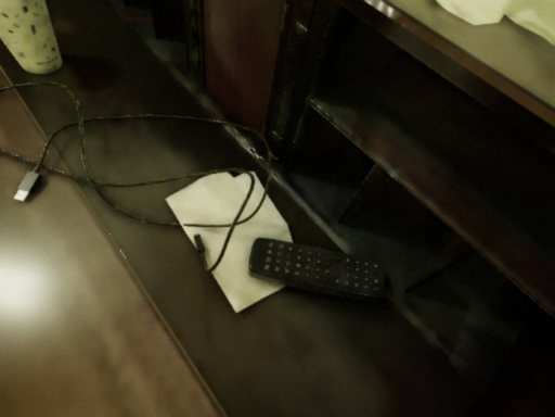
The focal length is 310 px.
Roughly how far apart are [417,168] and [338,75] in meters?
0.14

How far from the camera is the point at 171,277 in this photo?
1.142 ft

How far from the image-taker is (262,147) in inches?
18.52

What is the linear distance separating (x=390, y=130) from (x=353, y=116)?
43 millimetres

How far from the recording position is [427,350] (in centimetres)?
35.3

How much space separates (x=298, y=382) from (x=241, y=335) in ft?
0.25

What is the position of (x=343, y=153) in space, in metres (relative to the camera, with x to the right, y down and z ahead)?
(0.105, -0.088, 0.492)

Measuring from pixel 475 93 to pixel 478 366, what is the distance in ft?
1.00

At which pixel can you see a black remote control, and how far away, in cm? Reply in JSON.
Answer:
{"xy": [317, 269], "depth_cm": 35.3}

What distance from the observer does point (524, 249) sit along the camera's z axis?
280 millimetres

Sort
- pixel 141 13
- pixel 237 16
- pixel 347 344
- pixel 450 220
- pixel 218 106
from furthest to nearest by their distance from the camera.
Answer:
pixel 141 13
pixel 218 106
pixel 237 16
pixel 347 344
pixel 450 220

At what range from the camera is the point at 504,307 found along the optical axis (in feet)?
1.29

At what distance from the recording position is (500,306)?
1.287 feet

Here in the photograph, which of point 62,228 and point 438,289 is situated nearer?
point 62,228

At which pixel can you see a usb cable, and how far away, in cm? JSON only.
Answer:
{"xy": [34, 180], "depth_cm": 37.2}

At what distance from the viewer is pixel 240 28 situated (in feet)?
1.24

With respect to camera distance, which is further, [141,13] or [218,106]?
[141,13]

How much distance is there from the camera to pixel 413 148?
32.8cm

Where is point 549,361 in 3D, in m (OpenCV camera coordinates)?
(0.265, 0.149, 0.299)
